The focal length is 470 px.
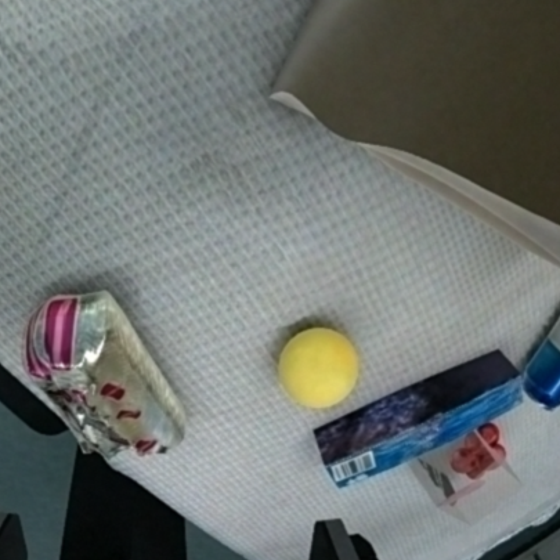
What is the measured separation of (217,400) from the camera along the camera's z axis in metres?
0.404

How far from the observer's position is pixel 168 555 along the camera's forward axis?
0.611m

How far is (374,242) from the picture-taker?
361 millimetres

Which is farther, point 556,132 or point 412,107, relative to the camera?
point 412,107

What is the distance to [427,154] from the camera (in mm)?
128

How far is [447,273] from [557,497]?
0.655m

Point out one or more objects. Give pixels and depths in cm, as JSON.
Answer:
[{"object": "yellow ball", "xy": [322, 376], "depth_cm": 33.6}, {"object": "blue box", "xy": [447, 414], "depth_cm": 41.2}, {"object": "silver snack packet", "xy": [100, 339], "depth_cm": 28.2}]

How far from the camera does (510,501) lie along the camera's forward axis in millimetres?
661

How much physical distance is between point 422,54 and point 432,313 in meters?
0.304

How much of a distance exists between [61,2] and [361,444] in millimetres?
424

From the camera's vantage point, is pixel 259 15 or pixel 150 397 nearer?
pixel 259 15

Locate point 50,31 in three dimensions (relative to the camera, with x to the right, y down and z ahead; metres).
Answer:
(-0.138, -0.155, 0.236)

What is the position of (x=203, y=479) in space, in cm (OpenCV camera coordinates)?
(-7.2, 20.8, 45.4)

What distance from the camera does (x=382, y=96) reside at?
0.529 feet

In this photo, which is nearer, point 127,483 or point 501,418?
point 501,418

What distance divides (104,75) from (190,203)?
0.104 metres

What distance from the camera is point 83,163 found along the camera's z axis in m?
0.283

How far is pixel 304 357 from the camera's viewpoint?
34.2 centimetres
